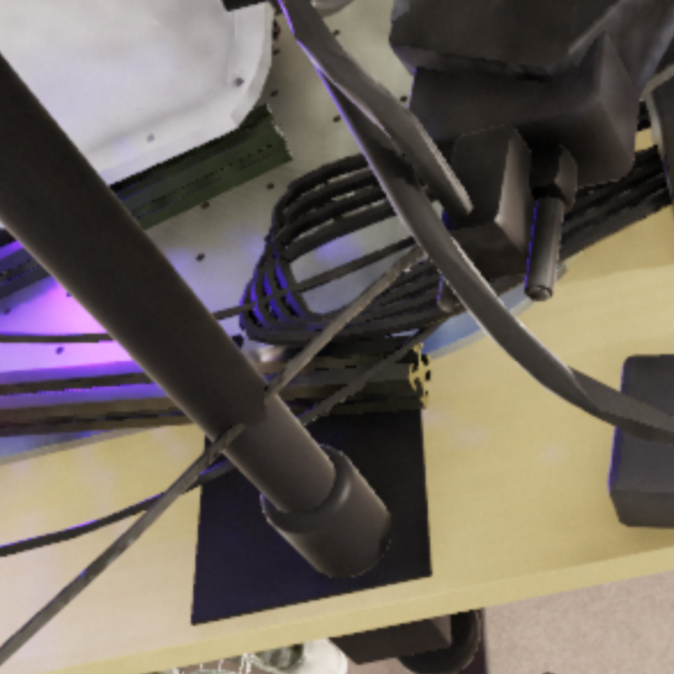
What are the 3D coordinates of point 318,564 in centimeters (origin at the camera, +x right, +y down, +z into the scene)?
(-0.7, 9.4, 42.6)

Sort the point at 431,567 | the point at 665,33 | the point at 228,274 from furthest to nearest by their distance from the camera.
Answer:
the point at 228,274 > the point at 431,567 > the point at 665,33

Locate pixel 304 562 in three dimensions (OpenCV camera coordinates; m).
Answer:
(-0.014, 0.098, 0.447)

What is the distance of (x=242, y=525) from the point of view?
47.2 centimetres

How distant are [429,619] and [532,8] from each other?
1.046ft

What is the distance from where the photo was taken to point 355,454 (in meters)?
0.471

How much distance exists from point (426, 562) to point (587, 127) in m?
0.285

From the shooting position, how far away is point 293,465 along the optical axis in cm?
37.9

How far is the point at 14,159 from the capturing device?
0.878 ft

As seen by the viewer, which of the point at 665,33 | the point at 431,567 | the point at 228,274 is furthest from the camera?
the point at 228,274

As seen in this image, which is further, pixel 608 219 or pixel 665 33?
pixel 608 219

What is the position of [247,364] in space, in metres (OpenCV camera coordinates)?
(-0.029, 0.010, 0.352)

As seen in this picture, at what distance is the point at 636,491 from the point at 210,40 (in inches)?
14.20

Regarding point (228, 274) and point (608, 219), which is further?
point (228, 274)

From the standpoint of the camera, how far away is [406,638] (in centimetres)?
45.4

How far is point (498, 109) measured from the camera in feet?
0.573

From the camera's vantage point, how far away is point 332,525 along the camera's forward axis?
40.1 centimetres

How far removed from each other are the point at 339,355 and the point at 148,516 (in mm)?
156

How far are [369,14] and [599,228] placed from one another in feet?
0.930

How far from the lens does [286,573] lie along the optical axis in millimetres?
447

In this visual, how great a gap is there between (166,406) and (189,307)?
0.190 metres

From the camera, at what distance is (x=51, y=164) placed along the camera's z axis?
27.4 centimetres
